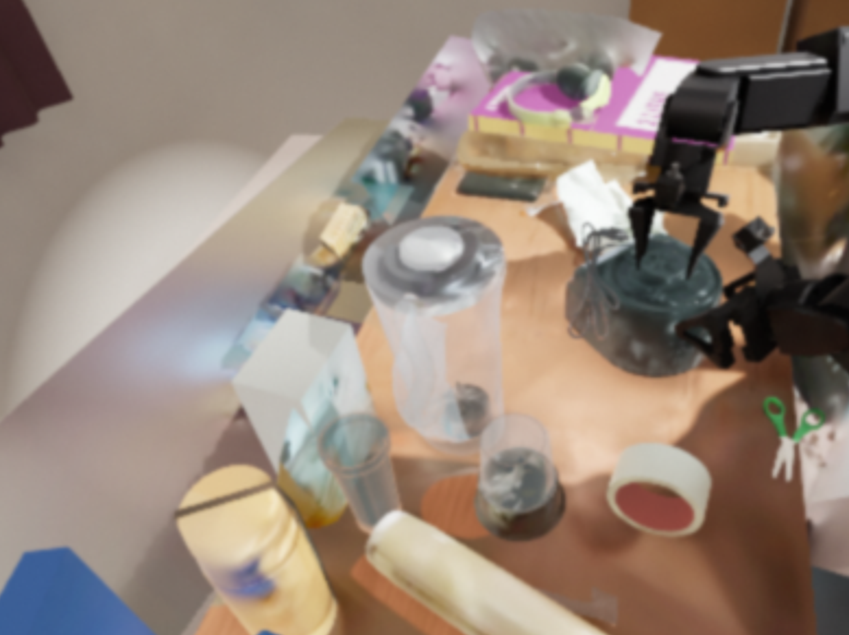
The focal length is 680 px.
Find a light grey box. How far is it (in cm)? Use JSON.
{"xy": [328, 356], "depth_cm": 69.0}
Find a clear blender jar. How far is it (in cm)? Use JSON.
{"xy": [426, 271], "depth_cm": 64.5}
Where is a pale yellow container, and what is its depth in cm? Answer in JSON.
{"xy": [295, 612], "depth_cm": 59.7}
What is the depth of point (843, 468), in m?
1.27
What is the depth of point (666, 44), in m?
2.39
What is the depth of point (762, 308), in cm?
69.4
